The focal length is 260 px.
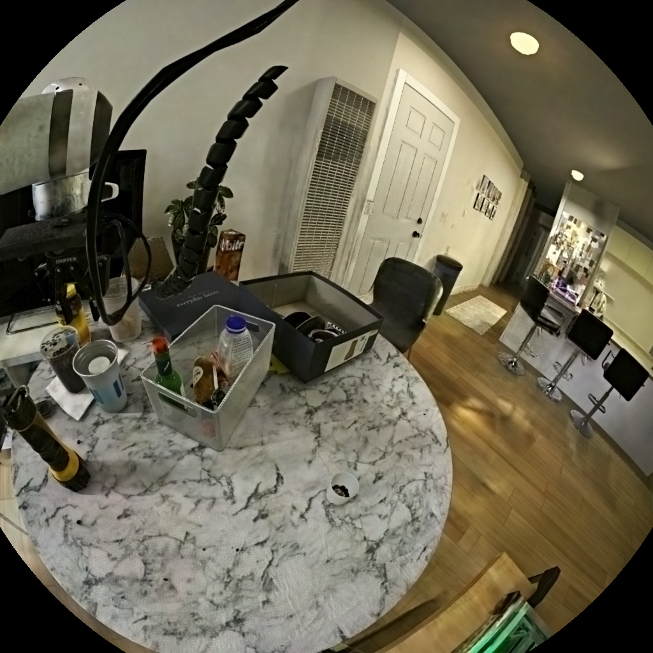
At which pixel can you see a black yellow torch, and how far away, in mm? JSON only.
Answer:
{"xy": [69, 472], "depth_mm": 216}

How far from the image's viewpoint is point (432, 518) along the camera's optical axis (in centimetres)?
36.6

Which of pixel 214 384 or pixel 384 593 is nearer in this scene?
pixel 384 593

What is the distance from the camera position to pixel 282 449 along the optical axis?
444 millimetres

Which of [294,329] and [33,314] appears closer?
[294,329]

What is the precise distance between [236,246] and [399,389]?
79.1 centimetres

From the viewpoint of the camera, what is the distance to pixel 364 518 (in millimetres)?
358

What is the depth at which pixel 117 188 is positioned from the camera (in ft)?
0.836

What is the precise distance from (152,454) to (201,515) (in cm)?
14.0

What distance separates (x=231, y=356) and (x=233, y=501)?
274 millimetres

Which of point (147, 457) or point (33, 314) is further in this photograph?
point (33, 314)

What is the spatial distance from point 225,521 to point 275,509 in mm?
82

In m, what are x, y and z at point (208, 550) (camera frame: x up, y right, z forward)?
(-0.323, -0.170, 0.256)

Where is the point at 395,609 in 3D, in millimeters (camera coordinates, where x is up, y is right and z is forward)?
(-1113, 272, 580)

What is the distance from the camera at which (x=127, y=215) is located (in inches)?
29.99

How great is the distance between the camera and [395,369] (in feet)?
2.360

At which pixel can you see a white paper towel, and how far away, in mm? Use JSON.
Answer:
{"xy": [60, 394], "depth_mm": 345}

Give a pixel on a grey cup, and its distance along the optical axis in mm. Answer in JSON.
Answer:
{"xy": [110, 382], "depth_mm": 350}

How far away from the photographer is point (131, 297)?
0.577 feet

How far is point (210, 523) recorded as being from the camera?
0.963 ft
